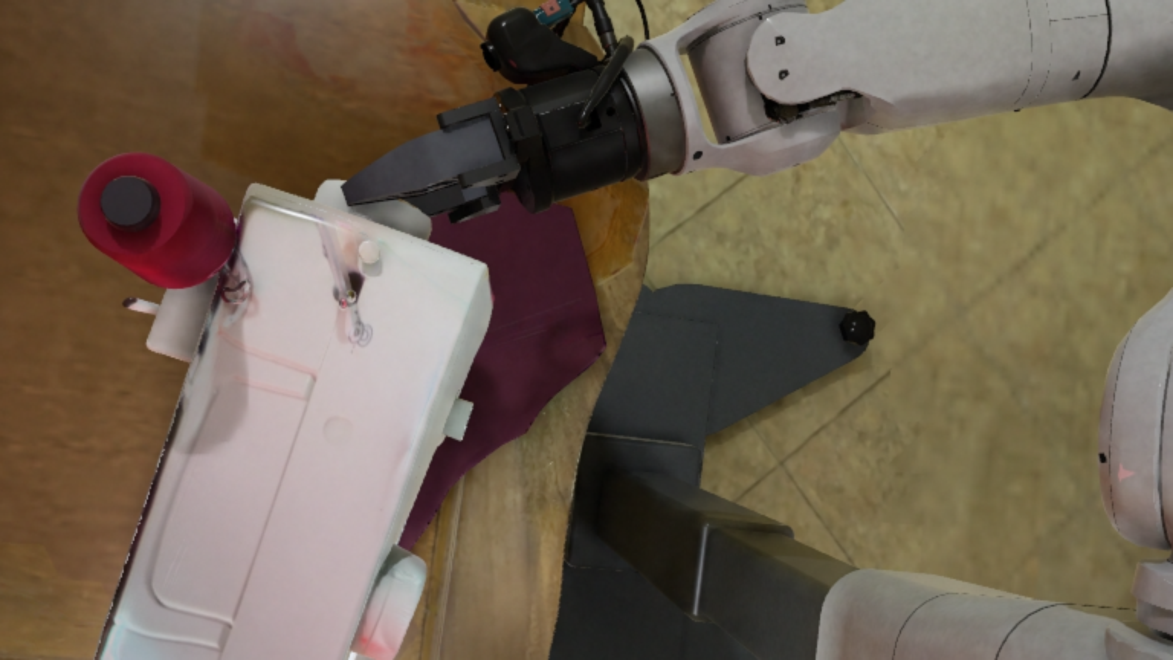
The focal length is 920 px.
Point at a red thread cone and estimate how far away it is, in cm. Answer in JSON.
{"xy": [144, 196], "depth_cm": 35.7}
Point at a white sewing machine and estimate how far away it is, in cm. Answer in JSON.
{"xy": [277, 492], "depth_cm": 45.0}
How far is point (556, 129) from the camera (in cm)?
50.5
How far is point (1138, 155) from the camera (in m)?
1.90
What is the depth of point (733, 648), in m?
1.65
